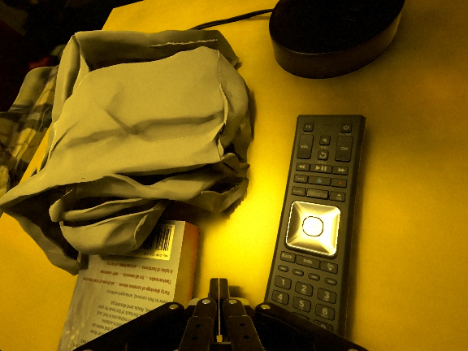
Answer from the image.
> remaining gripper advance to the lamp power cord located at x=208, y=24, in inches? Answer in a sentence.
Measured along the approach axis, the fingertips are short of the lamp power cord located at x=208, y=24 by 5.5 in.
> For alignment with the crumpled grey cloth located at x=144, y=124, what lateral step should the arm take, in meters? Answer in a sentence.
With respect to the gripper tips, the lateral displacement of the crumpled grey cloth located at x=144, y=124 is 0.063 m left.
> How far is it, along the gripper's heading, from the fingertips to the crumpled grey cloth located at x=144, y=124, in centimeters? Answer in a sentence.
In the gripper's forward direction, the gap from the tips to the crumpled grey cloth located at x=144, y=124 measures 1.5 cm.
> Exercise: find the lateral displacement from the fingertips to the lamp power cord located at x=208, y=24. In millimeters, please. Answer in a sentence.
Relative to the jaws, the side-to-side position of the lamp power cord located at x=208, y=24 is 13 mm left.
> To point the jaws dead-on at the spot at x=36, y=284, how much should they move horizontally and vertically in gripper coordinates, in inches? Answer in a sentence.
The alignment correction needed for the spot at x=36, y=284 in the gripper's frame is 8.3 in left and 1.3 in down.
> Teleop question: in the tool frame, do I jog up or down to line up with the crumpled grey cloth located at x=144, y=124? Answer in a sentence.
In the tool frame, the vertical direction toward the crumpled grey cloth located at x=144, y=124 is up.
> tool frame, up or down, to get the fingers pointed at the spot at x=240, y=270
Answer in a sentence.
In the gripper frame, pointing straight at the spot at x=240, y=270 requires the gripper to move up.
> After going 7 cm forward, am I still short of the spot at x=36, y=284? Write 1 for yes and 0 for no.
1
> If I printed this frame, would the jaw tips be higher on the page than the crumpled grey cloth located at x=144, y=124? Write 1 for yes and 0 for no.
0.
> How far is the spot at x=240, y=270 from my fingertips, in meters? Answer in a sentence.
From the fingertips, the distance to the spot at x=240, y=270 comes to 0.025 m.
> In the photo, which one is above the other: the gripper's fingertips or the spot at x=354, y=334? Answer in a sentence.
The gripper's fingertips appear above the spot at x=354, y=334 in the photo.
